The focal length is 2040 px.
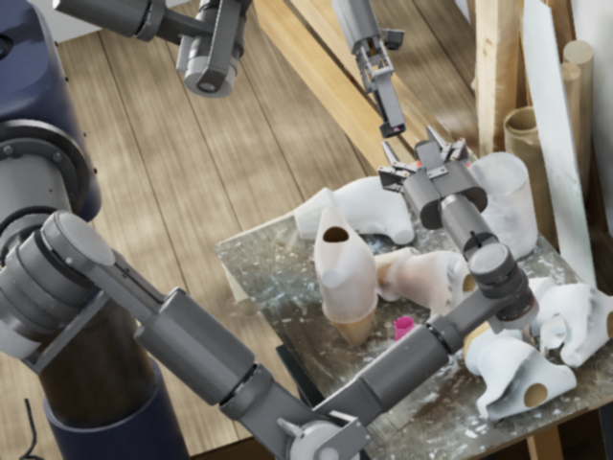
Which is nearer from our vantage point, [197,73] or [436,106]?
[197,73]

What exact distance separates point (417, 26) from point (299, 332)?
1.66 m

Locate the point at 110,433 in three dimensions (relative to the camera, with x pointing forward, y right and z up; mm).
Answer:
(2910, -279, -290)

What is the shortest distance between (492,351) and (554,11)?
40.41 inches

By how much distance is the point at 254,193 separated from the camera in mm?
4188

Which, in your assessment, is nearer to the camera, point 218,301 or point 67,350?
point 67,350

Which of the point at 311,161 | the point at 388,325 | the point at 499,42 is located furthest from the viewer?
the point at 311,161

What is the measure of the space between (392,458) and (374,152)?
4.319ft

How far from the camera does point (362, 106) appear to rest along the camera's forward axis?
4.12 meters

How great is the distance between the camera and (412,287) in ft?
9.84

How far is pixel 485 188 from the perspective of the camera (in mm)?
3098

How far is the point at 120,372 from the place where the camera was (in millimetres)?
2879

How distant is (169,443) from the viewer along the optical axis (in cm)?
298.6

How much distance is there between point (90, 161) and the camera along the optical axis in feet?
8.81

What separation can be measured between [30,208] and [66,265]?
12.4cm

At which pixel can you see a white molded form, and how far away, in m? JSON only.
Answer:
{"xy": [351, 286], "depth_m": 2.913}

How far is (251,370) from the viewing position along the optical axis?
2.39 m

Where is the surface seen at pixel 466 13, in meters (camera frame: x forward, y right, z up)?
(4.555, 0.357, 0.481)
